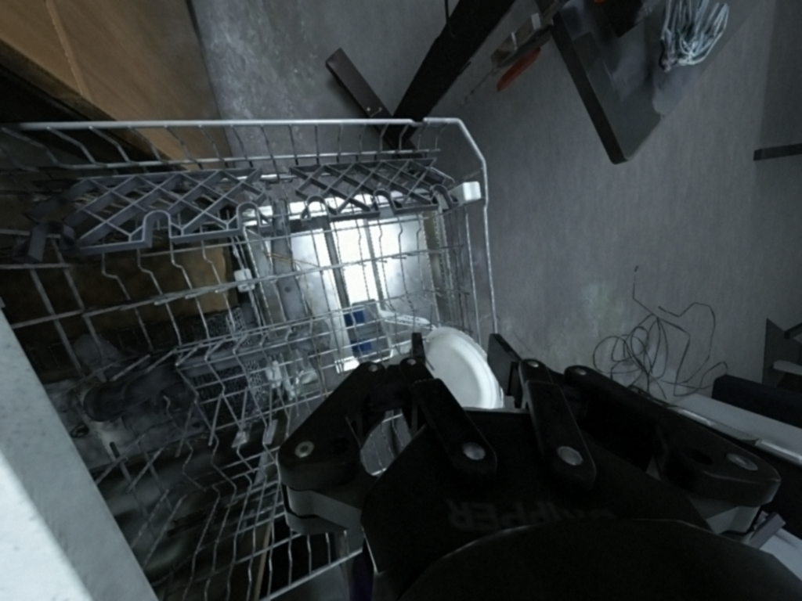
Query: Sideways distance, fingertips to point x=173, y=392? (in cm)
Result: Left 38.1 cm.
Query: Sideways distance, fingertips to point x=7, y=33? (in cm)
Result: Left 31.1 cm.
Query: Sideways distance, fingertips to point x=155, y=376? (in cm)
Result: Left 37.0 cm.
Query: From the camera, how far is point x=7, y=33? (in cm)
Result: 17.5 cm.
Query: How far does the hand need to go straight ahead to be even with point x=155, y=376? (in cm)
Result: 13.2 cm.
